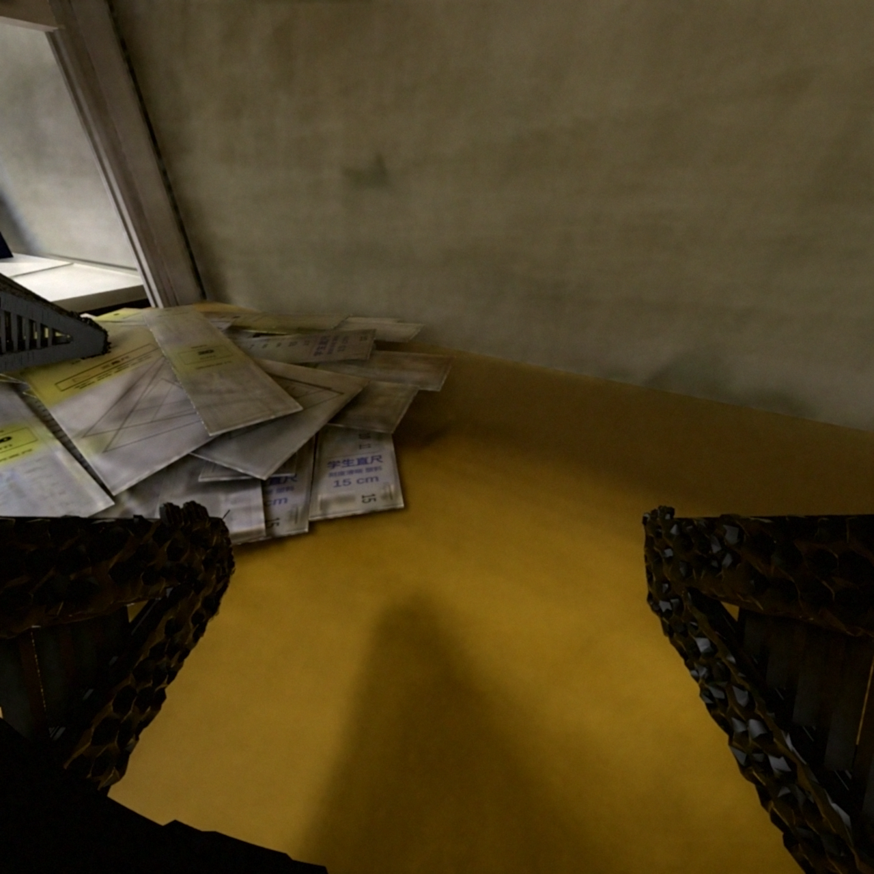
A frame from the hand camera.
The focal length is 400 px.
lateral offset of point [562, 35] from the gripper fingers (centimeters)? It's 6.6 cm right.
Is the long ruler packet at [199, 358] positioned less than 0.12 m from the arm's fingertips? Nope
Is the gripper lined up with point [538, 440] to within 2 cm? Nope
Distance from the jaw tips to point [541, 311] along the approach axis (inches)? 8.3 in along the approach axis.
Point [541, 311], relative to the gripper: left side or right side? Looks like right.
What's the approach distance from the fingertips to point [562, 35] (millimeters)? Looks like 159 mm.
